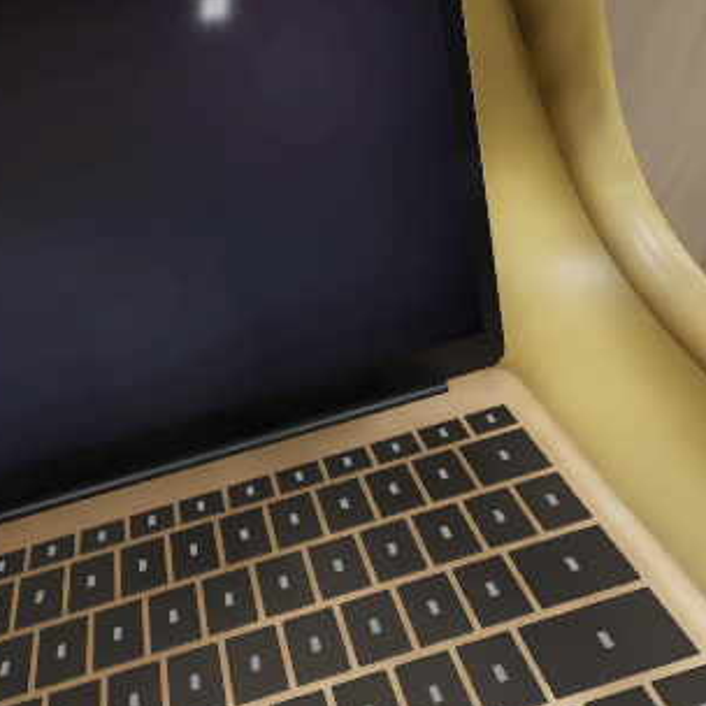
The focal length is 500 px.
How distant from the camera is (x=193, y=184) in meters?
0.167

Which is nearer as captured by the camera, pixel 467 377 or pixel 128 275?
pixel 128 275

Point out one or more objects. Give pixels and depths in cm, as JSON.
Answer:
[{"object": "gold laptop", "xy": [145, 240], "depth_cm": 16.9}]

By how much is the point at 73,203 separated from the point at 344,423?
0.463 feet

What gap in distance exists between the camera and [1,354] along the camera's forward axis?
16.8 cm

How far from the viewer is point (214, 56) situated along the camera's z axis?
151mm

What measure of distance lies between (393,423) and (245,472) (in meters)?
0.064

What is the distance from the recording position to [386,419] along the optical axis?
228 millimetres

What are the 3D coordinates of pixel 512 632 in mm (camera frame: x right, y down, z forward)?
(38, 76, 183)

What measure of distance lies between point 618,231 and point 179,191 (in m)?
0.188

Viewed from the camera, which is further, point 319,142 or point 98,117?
point 319,142

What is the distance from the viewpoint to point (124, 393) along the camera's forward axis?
0.629 ft

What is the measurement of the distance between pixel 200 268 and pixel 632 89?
39.7 cm

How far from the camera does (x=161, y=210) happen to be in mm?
167

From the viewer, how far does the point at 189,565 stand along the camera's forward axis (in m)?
0.188

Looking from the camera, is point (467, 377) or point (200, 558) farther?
point (467, 377)

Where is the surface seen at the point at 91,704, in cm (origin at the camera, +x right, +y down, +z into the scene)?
(-8.4, 10.4, 16.1)

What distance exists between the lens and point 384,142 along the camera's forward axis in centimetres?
18.6
